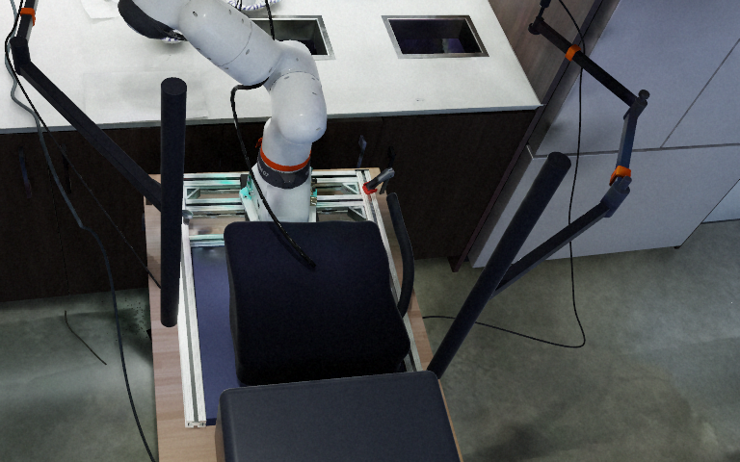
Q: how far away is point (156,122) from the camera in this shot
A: 1.91 metres
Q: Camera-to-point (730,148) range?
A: 2.64 metres
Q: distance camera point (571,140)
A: 2.37 metres
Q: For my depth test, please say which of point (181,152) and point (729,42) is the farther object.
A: point (729,42)
